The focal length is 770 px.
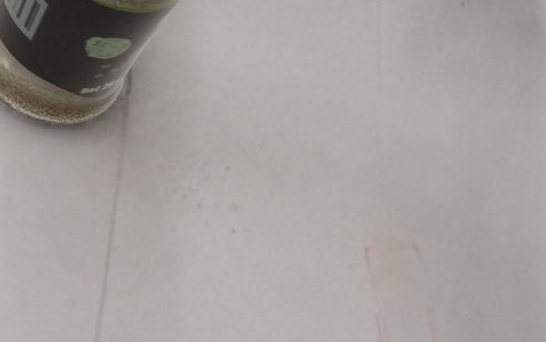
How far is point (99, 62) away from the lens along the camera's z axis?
0.19m

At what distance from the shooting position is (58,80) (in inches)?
7.69

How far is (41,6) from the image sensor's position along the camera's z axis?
0.573 ft

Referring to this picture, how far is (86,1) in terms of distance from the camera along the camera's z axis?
0.548 feet

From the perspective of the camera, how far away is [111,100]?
0.721ft

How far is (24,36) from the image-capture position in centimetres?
18.6

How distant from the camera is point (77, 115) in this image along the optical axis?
212 millimetres
